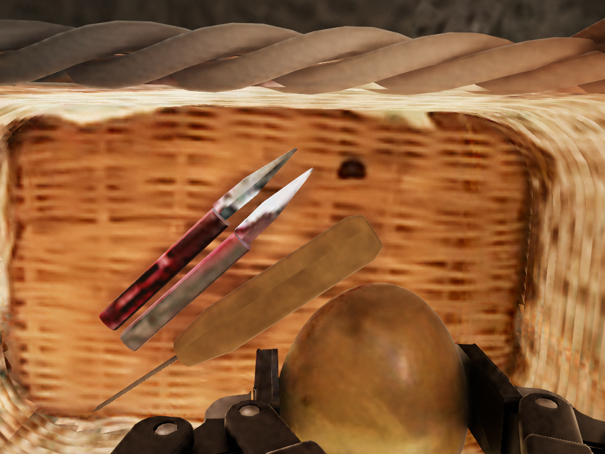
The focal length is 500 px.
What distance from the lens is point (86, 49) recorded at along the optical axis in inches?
3.42

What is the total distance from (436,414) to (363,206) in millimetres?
93

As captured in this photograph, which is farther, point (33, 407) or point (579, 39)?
point (33, 407)

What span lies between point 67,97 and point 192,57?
0.069 meters

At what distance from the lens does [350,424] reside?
13.7 centimetres

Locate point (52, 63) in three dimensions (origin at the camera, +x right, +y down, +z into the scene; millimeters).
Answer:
(-44, -29, 87)

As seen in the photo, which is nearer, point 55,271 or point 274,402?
point 274,402

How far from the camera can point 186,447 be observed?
106mm

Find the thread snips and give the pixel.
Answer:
(211, 227)

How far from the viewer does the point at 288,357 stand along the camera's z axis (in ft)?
0.488

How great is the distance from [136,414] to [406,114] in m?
0.173

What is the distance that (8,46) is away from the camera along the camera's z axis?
88 mm

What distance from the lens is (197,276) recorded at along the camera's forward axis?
0.199 metres

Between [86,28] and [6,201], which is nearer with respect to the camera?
[86,28]

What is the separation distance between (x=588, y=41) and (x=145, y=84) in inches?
3.37

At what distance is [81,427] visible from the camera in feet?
0.711

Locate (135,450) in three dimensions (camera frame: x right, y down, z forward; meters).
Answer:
(-0.034, 0.045, 0.101)

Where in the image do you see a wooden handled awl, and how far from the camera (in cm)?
[360,239], 19.4 cm

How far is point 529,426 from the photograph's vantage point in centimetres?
11.0
